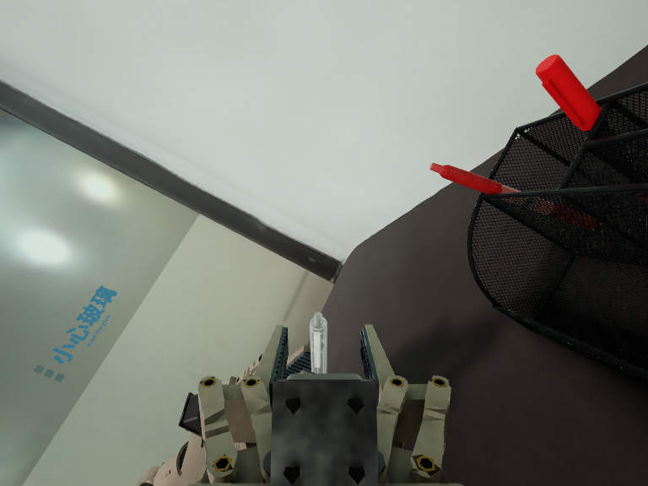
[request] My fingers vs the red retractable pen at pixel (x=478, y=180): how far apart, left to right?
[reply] I need to move sideways to line up with the red retractable pen at pixel (x=478, y=180), and the move is 11.4 centimetres right.
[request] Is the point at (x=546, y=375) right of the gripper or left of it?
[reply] Compared with the jaws, the point at (x=546, y=375) is off to the right.
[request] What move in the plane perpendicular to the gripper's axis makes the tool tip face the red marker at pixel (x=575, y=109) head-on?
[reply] Before approaching the red marker at pixel (x=575, y=109), the arm must first move 14.3 centimetres right and 13.7 centimetres up.
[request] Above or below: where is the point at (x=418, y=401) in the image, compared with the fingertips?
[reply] The point at (x=418, y=401) appears below the fingertips in the image.
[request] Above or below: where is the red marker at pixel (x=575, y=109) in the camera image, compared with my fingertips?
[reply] In the camera image, the red marker at pixel (x=575, y=109) is above the fingertips.
